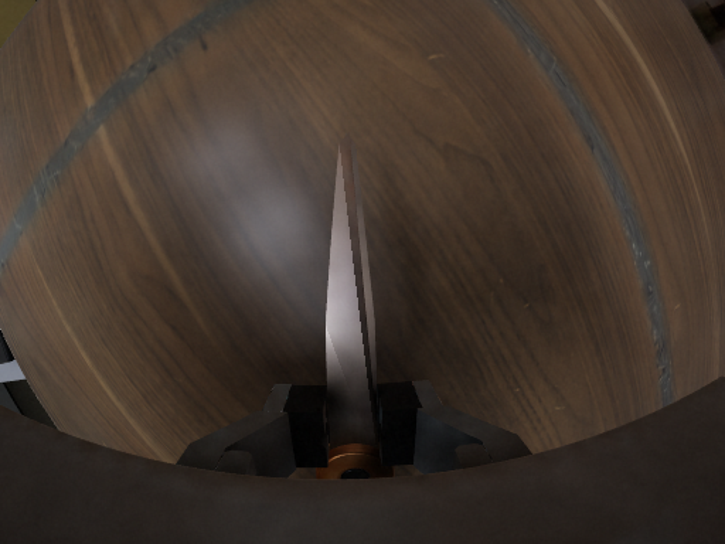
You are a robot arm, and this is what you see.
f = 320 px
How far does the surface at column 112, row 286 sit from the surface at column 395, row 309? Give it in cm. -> 16.7 centimeters.
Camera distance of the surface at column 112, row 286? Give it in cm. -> 15.4 centimeters.
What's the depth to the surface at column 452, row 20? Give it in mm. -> 136 millimeters.
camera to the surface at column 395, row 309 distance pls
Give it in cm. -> 16.0 centimeters.
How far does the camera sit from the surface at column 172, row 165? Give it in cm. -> 14.5 centimeters.
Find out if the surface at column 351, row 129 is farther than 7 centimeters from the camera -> Yes.
